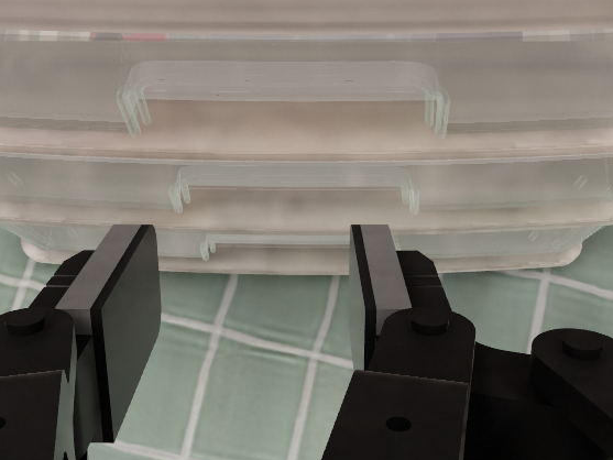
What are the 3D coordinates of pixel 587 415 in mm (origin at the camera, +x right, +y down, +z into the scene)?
(31, 21, 94)

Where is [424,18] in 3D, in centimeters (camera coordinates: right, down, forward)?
(2.0, -3.5, 13.7)

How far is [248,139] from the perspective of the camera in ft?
0.650

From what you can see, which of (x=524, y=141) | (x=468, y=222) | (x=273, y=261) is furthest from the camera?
(x=273, y=261)

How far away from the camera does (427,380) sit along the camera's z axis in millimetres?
88

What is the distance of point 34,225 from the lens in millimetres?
264

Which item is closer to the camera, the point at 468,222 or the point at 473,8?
the point at 473,8

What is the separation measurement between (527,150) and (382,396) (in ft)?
0.415

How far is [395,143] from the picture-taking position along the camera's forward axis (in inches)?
7.76

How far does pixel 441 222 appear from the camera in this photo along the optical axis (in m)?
0.255

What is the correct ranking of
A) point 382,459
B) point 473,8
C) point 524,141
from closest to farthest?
point 382,459 → point 473,8 → point 524,141

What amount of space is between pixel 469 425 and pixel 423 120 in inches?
4.18

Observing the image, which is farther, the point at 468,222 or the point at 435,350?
the point at 468,222

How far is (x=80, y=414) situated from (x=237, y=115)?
0.102 m

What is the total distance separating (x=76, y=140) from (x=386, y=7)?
3.75 inches

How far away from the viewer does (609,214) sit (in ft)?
0.835

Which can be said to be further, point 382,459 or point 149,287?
point 149,287

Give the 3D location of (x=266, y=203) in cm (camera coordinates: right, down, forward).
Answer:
(-1.2, -0.8, 25.8)

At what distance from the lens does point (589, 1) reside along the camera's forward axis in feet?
0.437

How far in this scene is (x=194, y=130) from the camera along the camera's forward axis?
0.199 m

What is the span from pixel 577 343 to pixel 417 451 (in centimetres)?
3.5

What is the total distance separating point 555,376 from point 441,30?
0.219 ft

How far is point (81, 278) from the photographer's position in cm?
12.7
